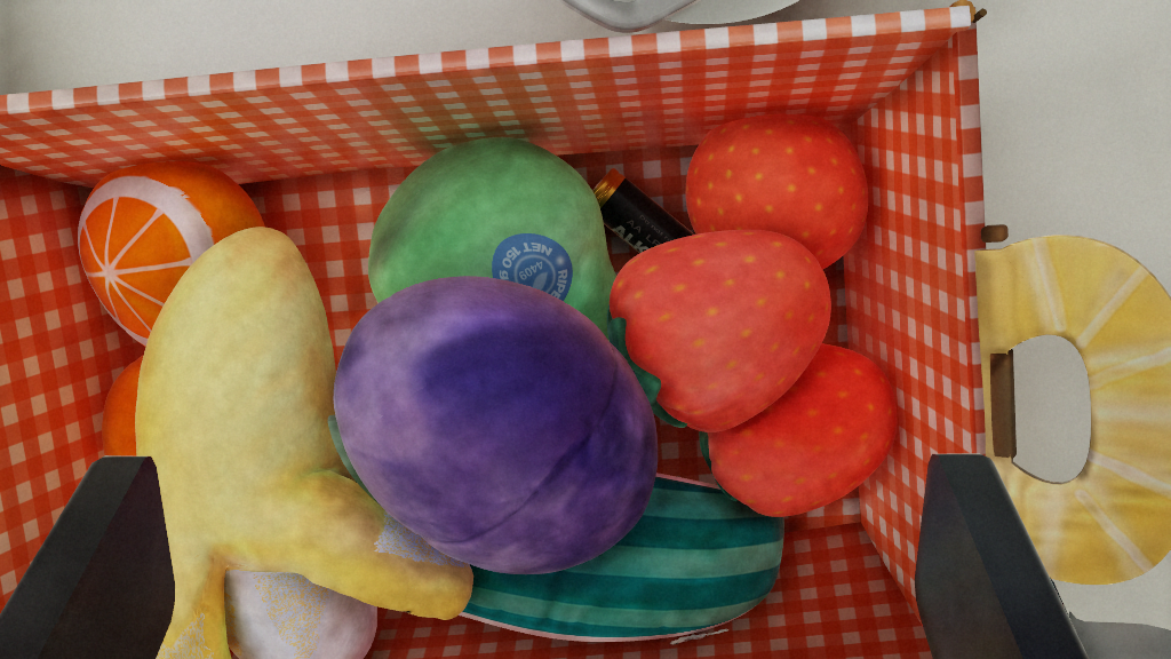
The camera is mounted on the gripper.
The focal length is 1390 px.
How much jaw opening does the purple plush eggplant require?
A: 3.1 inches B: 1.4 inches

A: 3.1 inches

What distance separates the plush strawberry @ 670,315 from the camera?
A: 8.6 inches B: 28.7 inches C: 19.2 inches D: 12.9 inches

D: 12.9 inches

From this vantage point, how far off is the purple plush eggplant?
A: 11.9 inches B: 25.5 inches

A: 11.9 inches

